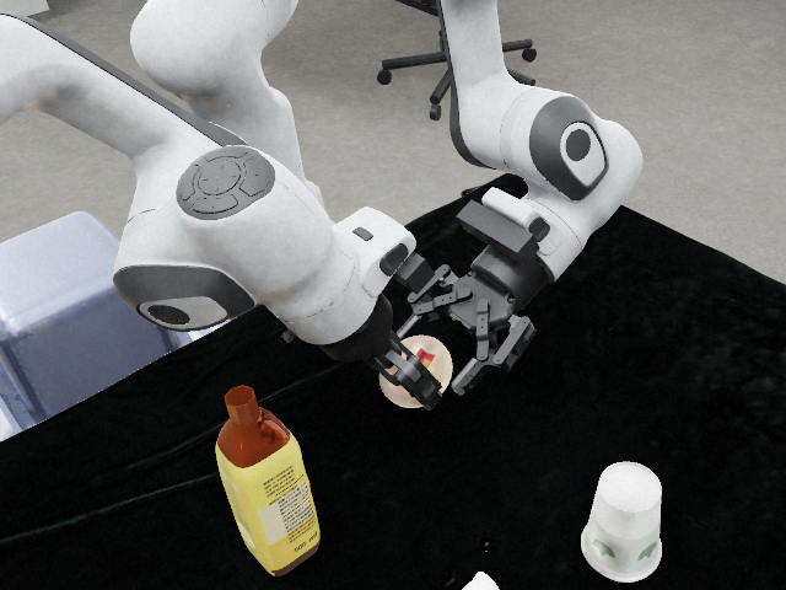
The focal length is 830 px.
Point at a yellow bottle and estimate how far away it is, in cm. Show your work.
Location: (269, 520)
Opposite edges: (226, 492), (304, 466)
Apparent span = sqrt((304 - 226)**2 + (492 - 466)**2) = 82 px
True span ~ 7.0 cm
Distance = focal length * true span / apparent span = 830 * 7.0 / 82 = 70.9 cm
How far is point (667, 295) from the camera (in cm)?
104.9
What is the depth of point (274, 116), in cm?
95.8
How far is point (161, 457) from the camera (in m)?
0.872
